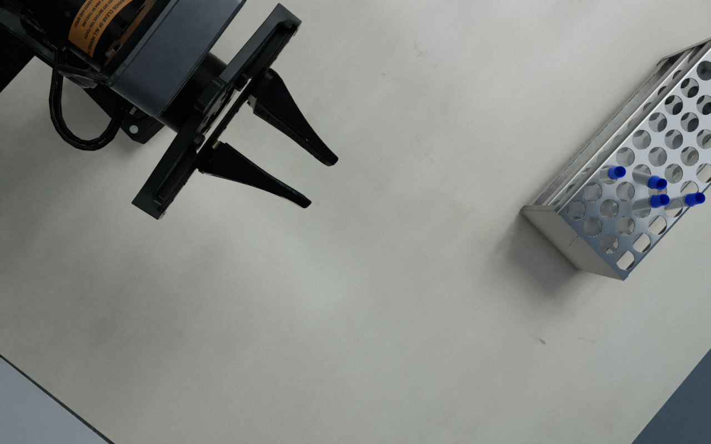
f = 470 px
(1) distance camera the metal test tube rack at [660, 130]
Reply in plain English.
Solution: The metal test tube rack at [660, 130] lies at roughly 59.2 centimetres from the camera.
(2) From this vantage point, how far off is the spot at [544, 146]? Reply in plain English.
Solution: The distance from the camera to the spot at [544, 146] comes out to 58.5 centimetres.
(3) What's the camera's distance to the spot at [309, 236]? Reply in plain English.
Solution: The picture puts the spot at [309, 236] at a depth of 56.2 centimetres.
